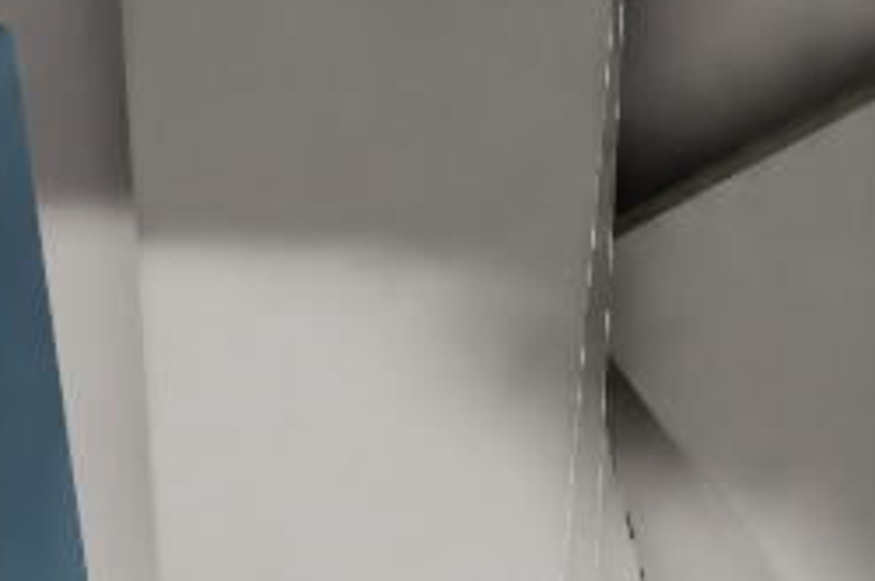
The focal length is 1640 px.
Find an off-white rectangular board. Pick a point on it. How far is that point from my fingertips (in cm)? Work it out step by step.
Where the fingertips would meet: pixel (494, 337), depth ≈ 7.0 cm
Off-white rectangular board: pixel (355, 484), depth ≈ 13.9 cm
Ahead = object depth - fingertip depth = 13.9 - 7.0 = 6.9 cm
Right of the fingertips ≈ -1.2 cm
Down from the fingertips ≈ 1.6 cm
Straight-line distance = √(ahead² + right² + down²) = √(6.9² + (-1.2)² + 1.6²) = 7.2 cm
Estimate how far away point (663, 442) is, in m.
0.15
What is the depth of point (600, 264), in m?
0.13
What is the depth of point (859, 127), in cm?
12.4
